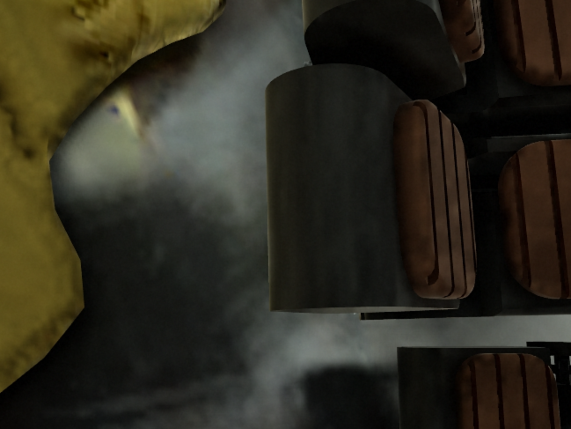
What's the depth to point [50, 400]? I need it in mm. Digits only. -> 66
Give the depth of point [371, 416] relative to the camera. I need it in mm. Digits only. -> 97
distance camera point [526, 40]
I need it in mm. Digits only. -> 64
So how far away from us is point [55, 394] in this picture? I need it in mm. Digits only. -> 67
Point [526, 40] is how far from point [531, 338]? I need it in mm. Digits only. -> 96
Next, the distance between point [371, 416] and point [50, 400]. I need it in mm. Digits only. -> 54
